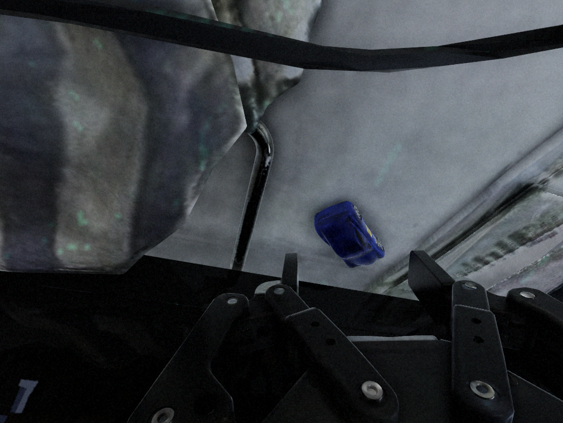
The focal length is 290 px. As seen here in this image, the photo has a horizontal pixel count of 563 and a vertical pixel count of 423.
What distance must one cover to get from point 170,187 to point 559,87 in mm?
196

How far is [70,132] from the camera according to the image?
91 mm

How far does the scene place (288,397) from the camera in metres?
0.073

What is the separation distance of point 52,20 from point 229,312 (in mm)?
90

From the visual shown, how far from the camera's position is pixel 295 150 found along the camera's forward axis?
6.89 inches

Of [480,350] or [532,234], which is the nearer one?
[480,350]

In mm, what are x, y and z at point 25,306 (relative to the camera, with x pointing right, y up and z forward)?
(-134, -50, 157)

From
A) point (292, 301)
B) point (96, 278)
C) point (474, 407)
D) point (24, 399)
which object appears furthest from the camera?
point (96, 278)

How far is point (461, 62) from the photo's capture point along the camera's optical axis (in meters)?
0.079

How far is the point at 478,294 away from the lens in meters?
0.105

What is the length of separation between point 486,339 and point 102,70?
132mm

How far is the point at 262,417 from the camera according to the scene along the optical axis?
14.9cm

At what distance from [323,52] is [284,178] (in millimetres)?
123

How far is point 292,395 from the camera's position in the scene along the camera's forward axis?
7.3 cm

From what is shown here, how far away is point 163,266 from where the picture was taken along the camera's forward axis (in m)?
0.189

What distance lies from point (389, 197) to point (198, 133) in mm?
143

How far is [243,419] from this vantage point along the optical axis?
0.481ft

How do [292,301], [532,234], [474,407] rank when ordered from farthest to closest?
[532,234], [292,301], [474,407]

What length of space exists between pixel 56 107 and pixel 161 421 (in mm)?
88

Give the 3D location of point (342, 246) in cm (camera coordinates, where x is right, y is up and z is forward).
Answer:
(4.4, -2.5, 19.9)

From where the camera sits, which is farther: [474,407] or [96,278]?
[96,278]

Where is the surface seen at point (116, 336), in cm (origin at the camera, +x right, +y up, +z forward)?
(-8.8, -6.7, 15.8)

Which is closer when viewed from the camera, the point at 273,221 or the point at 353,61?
the point at 353,61
